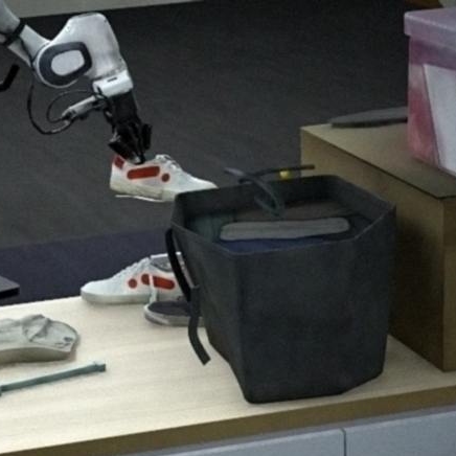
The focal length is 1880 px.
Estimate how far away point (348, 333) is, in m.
3.266
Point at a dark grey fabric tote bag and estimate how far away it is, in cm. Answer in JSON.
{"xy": [291, 257], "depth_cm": 320.8}
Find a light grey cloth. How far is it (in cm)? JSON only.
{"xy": [18, 335], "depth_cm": 363.7}
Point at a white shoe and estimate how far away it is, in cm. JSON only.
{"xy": [158, 180], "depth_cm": 394.0}
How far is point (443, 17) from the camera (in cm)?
340.4
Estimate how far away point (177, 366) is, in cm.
350.1
